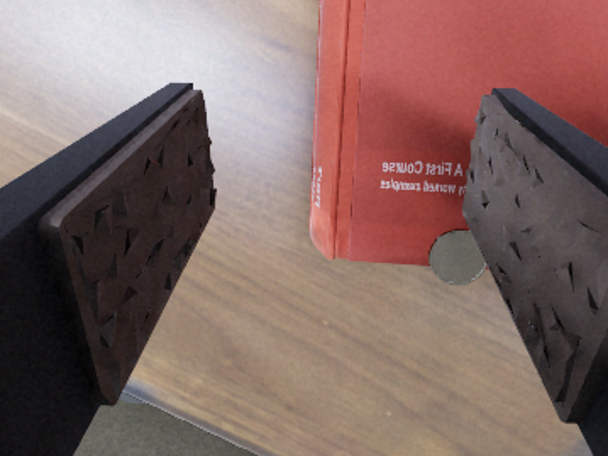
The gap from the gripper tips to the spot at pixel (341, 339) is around 17.7 centimeters.
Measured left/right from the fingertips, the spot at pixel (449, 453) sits 6.5 centimeters to the right.
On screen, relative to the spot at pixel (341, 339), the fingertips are higher.
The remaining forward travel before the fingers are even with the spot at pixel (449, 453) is 7.9 centimeters.
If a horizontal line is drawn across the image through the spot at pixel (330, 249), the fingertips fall above it.
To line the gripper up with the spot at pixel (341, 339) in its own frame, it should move 0.3 centimeters to the right and 14.9 centimeters down.
